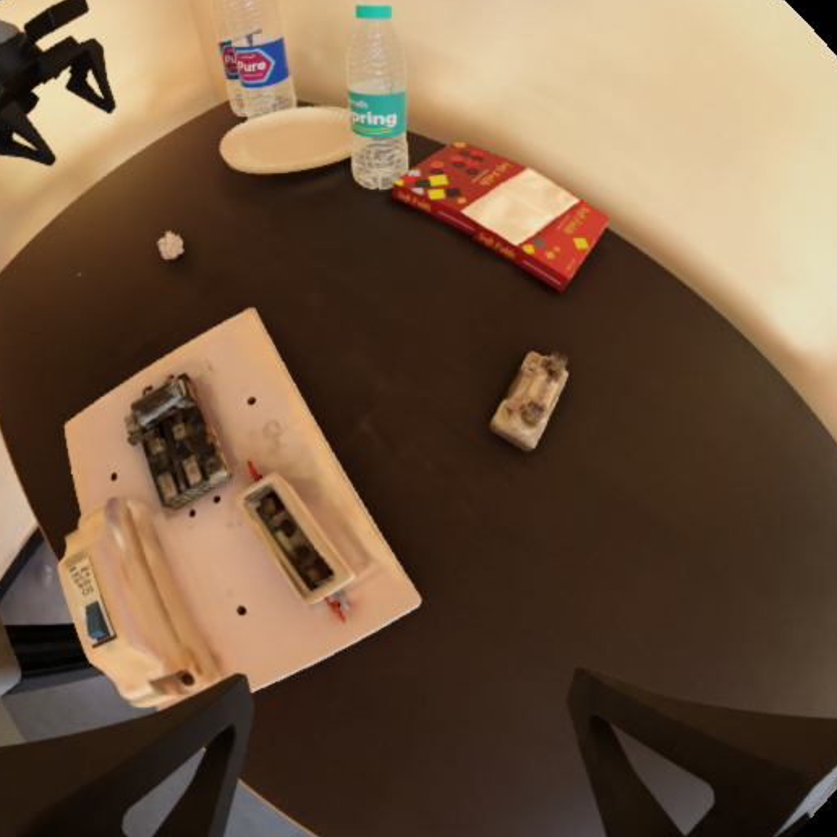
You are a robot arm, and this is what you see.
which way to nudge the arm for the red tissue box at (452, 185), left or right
right
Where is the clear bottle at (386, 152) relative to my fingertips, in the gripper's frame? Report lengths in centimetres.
left: 1.2 cm; up: 32.6 cm; forward: 28.6 cm
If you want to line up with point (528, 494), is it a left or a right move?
right
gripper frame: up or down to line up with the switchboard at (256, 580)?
down
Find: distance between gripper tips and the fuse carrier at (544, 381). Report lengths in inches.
approximately 9.7 in
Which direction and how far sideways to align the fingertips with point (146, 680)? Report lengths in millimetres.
left: 130 mm
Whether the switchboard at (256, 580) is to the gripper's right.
no
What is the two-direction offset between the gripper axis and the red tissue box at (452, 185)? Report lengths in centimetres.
right: 5.9 cm; up: 30.0 cm
